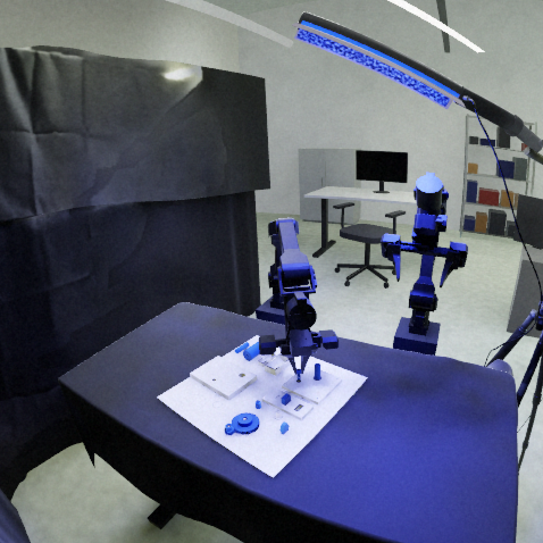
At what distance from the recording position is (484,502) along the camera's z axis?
47.2 centimetres

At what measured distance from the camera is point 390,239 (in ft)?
2.357

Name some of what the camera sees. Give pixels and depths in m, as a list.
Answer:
- light stand [387, 57]: 0.599 m
- white task board [240, 389]: 0.843 m

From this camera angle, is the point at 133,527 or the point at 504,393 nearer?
the point at 504,393

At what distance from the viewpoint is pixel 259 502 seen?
0.567m

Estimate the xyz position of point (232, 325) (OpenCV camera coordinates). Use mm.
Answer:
(-132, 180, 1180)

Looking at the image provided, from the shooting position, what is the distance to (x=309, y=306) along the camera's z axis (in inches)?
27.94

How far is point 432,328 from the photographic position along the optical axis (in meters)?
1.076

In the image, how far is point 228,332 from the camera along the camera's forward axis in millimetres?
1138

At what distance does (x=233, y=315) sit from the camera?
1.245 meters

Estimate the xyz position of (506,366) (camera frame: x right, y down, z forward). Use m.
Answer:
(0.680, 0.270, 0.854)

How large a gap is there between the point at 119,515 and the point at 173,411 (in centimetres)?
87.8

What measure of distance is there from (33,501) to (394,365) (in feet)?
5.493

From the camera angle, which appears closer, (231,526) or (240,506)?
(240,506)

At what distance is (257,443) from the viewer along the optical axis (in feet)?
2.241

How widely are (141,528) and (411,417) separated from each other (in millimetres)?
1171

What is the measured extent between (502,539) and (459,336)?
2.152 meters

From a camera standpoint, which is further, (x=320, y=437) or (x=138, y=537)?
(x=138, y=537)
